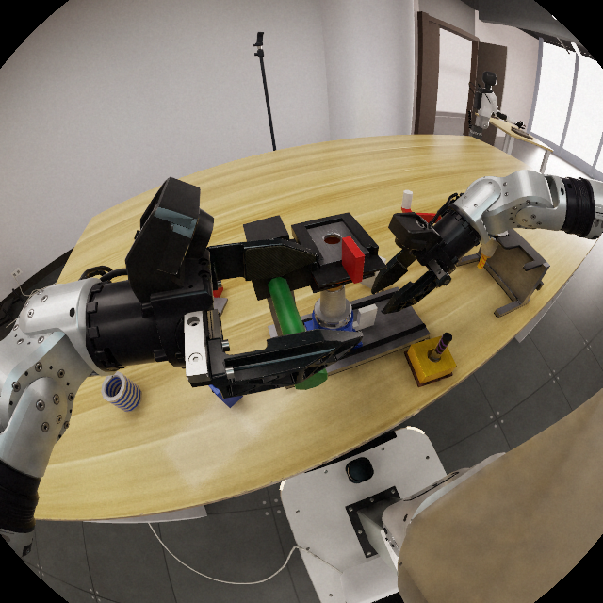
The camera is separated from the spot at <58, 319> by 4 in.
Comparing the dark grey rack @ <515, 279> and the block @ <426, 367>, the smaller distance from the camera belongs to the block.
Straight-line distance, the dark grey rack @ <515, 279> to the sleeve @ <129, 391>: 25 in.
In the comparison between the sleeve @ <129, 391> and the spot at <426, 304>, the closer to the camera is the sleeve @ <129, 391>.
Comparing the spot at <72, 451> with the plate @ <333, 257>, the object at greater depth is the spot at <72, 451>.
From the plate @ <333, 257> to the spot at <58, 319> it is 8 in.
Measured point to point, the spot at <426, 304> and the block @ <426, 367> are 5 in apart.
